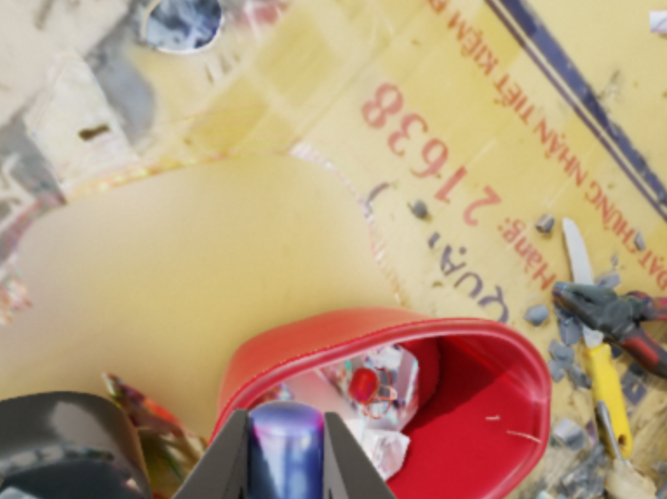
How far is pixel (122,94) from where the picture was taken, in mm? Depth: 243mm.
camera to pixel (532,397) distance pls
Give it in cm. That's 28.4cm.
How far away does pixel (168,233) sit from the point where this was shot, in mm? About 257mm.
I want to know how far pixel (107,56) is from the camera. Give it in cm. I'd estimate 23.9cm.
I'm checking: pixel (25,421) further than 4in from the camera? Yes
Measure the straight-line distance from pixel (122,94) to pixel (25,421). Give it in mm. I'd say 187mm.
